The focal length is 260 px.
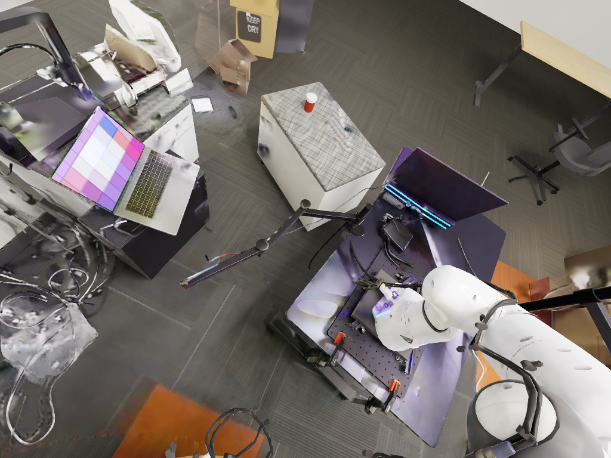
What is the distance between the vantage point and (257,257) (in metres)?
1.722

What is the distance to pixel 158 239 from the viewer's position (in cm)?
127.9

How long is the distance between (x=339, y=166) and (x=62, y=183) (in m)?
1.216

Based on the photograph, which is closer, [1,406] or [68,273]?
[1,406]

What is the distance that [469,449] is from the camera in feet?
0.881

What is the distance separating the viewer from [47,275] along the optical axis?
138.8cm

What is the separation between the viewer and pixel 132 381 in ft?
4.209

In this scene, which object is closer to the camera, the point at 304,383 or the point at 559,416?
the point at 559,416

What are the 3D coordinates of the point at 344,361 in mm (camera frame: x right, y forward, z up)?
(123, 805, -415)

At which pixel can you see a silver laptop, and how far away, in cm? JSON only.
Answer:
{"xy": [156, 203], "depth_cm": 109.7}

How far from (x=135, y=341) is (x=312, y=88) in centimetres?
185.3

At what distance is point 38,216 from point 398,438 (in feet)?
7.745

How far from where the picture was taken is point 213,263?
1.633 meters

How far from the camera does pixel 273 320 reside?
1500 mm

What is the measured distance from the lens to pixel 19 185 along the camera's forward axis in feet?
5.084

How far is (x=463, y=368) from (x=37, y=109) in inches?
106.80

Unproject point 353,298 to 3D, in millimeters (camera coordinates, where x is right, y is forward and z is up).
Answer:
(167, 892, -242)

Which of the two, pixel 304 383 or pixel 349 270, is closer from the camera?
pixel 349 270
